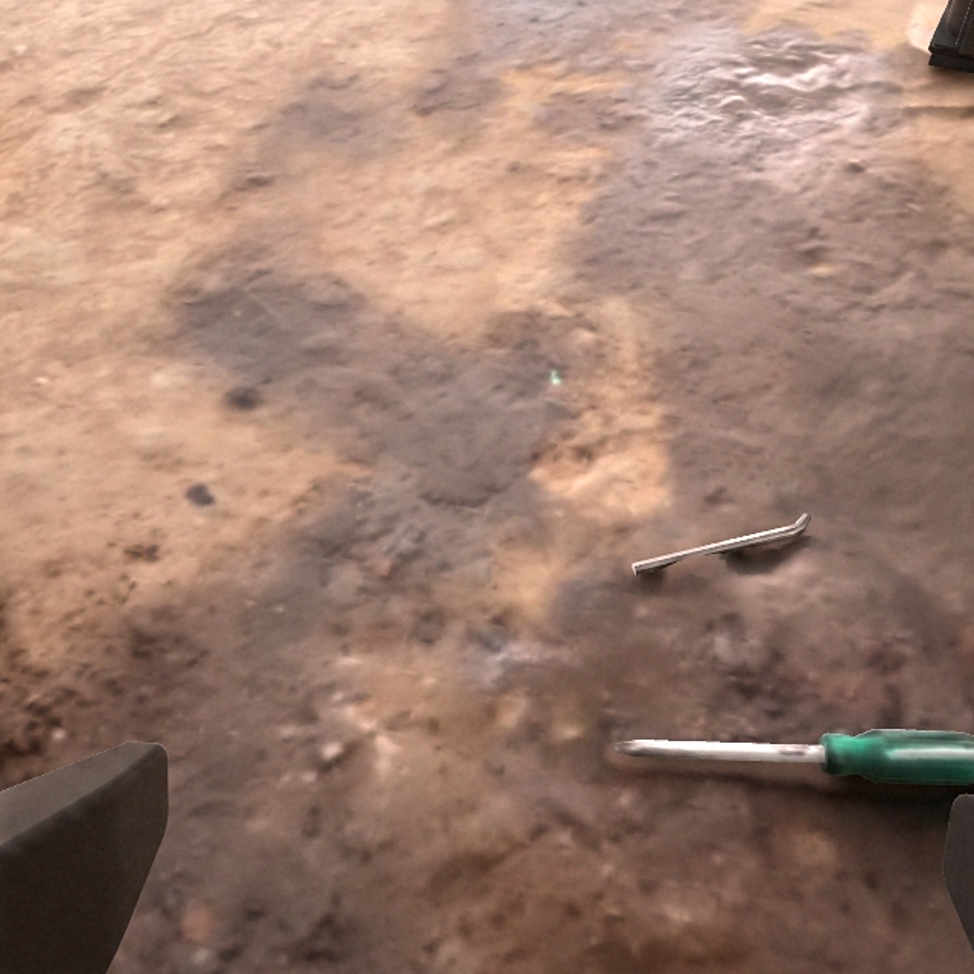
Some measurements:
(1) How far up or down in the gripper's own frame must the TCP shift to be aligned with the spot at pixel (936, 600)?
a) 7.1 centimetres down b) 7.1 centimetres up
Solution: a)
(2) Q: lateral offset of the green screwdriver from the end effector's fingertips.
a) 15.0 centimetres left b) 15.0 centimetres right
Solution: b)
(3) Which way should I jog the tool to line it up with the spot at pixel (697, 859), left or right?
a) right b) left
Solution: a)
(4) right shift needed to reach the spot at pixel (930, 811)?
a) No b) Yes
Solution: b)
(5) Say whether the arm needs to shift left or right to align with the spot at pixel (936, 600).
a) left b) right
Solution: b)
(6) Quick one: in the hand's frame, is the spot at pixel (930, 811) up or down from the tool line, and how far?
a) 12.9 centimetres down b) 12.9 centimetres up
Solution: a)
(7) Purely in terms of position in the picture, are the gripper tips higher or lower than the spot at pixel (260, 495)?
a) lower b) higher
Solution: a)
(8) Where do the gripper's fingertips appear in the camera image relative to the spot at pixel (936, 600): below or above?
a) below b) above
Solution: a)
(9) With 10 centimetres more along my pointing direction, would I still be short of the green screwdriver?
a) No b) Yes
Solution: b)
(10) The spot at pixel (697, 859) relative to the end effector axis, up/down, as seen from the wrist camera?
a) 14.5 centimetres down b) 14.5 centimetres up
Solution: a)
